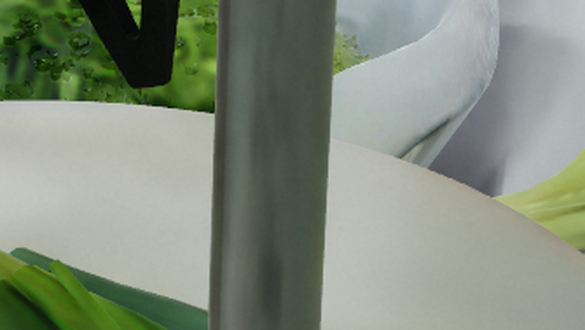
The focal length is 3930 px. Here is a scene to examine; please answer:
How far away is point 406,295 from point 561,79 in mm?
366

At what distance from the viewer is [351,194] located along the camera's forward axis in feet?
3.952

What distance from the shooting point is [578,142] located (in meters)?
1.463

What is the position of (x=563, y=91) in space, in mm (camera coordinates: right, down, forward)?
(103, -28, 1497)

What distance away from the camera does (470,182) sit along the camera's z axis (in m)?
1.433

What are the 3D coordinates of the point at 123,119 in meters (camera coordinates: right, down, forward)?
(-0.053, -0.014, 1.241)

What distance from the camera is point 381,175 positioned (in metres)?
1.216

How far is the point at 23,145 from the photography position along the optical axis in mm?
1223

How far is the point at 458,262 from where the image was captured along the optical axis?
1171mm

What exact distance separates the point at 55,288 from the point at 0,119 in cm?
16.3

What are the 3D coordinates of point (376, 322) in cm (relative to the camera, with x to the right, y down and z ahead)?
(2.4, 4.6, 114.0)

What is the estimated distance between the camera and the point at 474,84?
142.3cm

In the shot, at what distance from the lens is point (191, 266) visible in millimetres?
1164

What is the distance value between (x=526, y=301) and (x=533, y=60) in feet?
1.229

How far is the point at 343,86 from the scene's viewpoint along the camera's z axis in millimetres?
1380

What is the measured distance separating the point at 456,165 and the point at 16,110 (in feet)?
0.820
